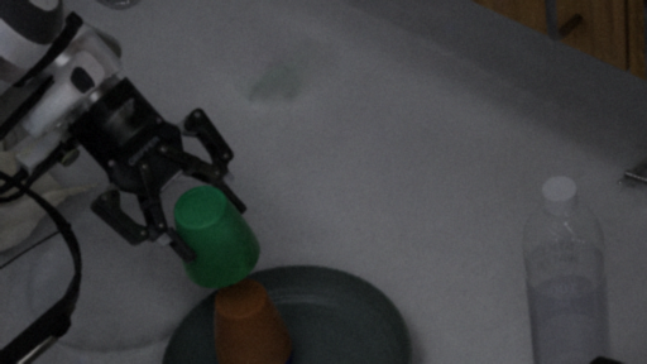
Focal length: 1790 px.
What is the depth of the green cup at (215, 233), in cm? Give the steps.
Real size ≈ 9.9 cm
Edges: (203, 185), (228, 285)
Apparent size = √((228 - 203)² + (285 - 185)²) = 103 px
Depth = focal length · real size / apparent size = 1790 · 9.9 / 103 = 172.0 cm
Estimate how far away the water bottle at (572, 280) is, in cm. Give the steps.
Real size ≈ 7.0 cm
Edges: (525, 283), (606, 279)
Apparent size = √((606 - 525)² + (283 - 279)²) = 81 px
Depth = focal length · real size / apparent size = 1790 · 7.0 / 81 = 154.7 cm
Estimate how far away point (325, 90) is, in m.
2.06
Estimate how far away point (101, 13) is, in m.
2.22
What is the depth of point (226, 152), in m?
1.70
